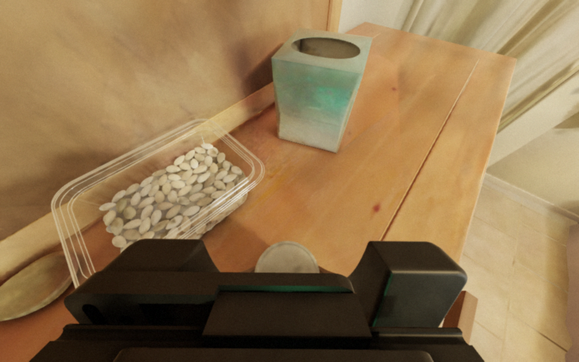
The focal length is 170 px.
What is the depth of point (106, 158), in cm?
20.8
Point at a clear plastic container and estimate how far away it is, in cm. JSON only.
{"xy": [86, 195], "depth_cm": 19.3}
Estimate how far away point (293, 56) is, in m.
0.215
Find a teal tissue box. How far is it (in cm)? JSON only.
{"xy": [319, 107], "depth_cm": 24.4}
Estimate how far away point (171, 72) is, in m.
0.213
